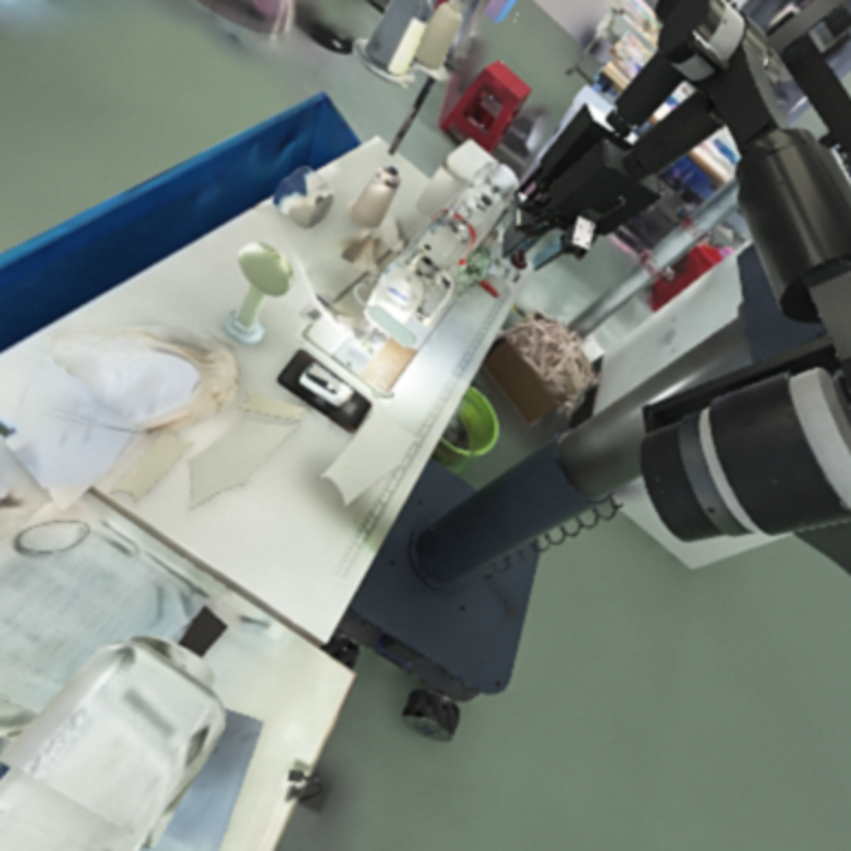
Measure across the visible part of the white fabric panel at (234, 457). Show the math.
Real size ≈ 7.1 cm
Edge pixels: (218, 437), (249, 477)
Size in the image = √((249 − 218)² + (477 − 437)²) = 51 px
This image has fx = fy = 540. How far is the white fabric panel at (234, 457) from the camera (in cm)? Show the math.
Distance from the camera = focal length × real size ÷ size in the image = 540 × 7.1 ÷ 51 = 75.2 cm
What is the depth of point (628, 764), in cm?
168.2
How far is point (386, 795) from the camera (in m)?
1.29
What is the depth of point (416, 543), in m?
1.39
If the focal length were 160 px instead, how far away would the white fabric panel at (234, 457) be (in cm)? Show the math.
Distance from the camera = focal length × real size ÷ size in the image = 160 × 7.1 ÷ 51 = 22.3 cm
